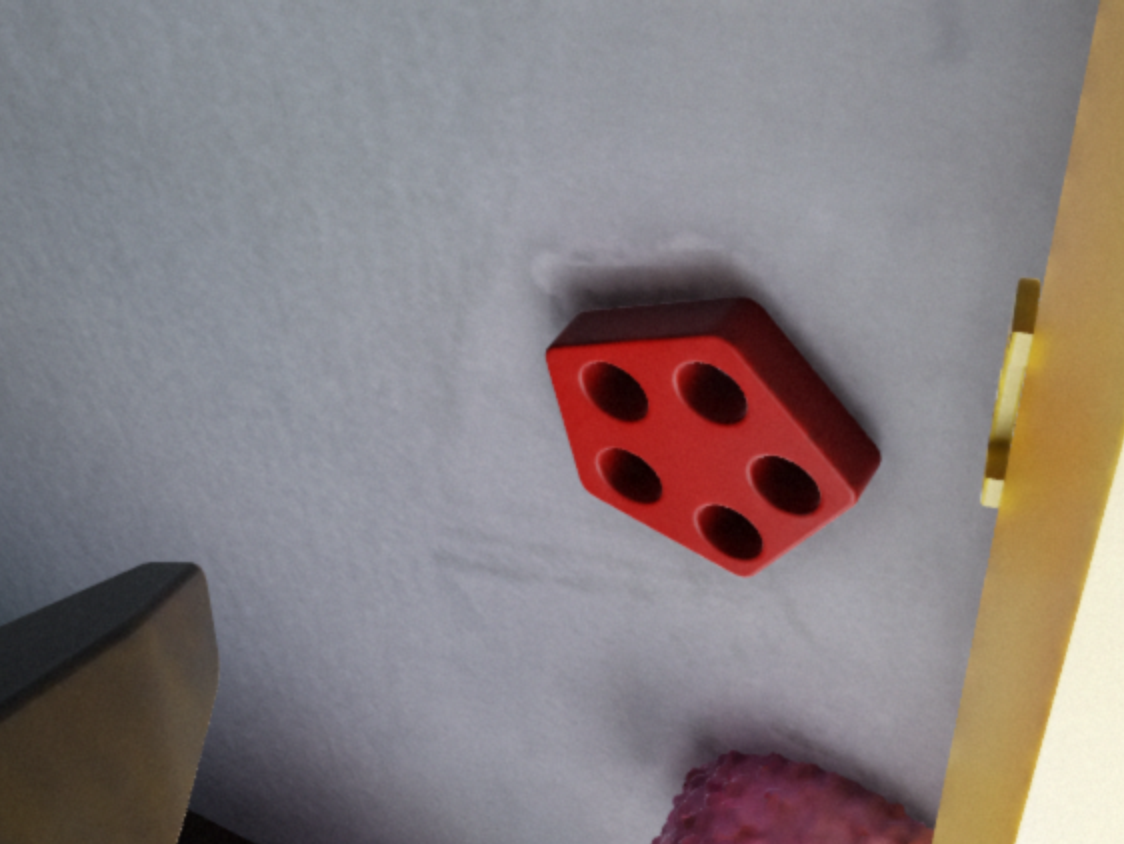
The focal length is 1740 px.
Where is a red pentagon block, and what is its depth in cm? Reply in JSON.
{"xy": [763, 499], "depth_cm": 27.5}
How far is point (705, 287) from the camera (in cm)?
26.4
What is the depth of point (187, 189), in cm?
31.6
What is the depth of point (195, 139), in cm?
30.4
